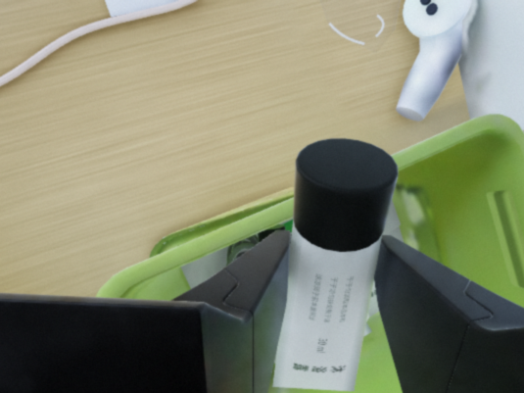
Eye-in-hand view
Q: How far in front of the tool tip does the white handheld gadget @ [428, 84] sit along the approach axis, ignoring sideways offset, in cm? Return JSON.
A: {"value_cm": 27.2}
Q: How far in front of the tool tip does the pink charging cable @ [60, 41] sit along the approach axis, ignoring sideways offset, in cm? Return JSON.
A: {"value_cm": 23.5}
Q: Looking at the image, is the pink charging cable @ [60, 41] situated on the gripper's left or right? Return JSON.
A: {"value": "left"}
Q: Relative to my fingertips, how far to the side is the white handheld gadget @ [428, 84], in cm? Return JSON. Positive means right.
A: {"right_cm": 10.9}
